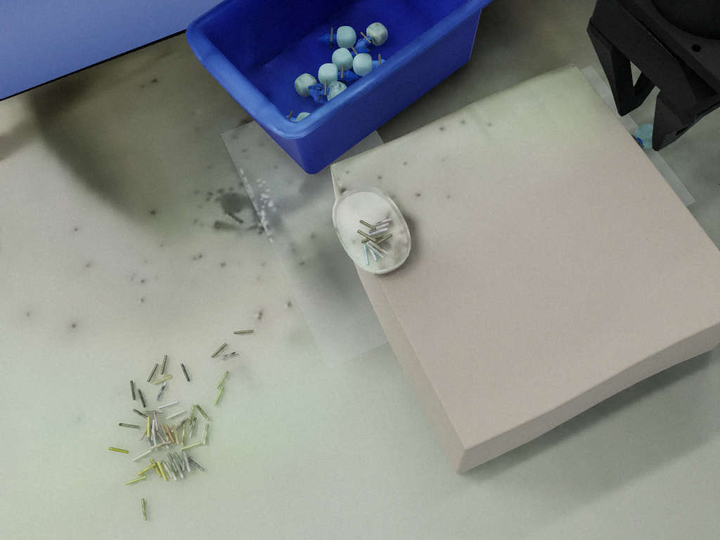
The z-distance from the camera to the pale pinkish-beige box at (506,200) is 13.7 inches.
distance from the pale cyan knob at (345,39) to the pale pinkish-beige box at (506,200) is roughly 6.7 inches
From where the picture was taken, point (84,251) is about 16.3 inches away.
The pale cyan knob at (345,39) has a depth from the camera of 17.9 inches.
From the viewpoint of this photo, point (658,322) is 12.5 inches away.
Point (65,350) has a depth from the camera of 15.4 inches.
In this image, the depth of point (651,31) is roughly 13.0 inches.
The actual distance between point (651,31) and point (208,377) is close to 10.5 inches.
